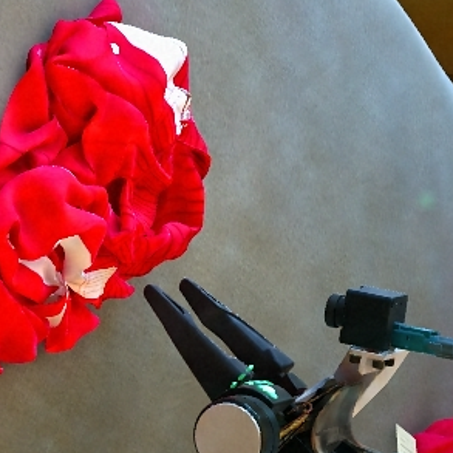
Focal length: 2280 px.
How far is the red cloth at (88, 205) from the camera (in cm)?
129.3
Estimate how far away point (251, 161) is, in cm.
147.6
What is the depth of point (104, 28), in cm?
127.0
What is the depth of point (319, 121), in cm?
157.3
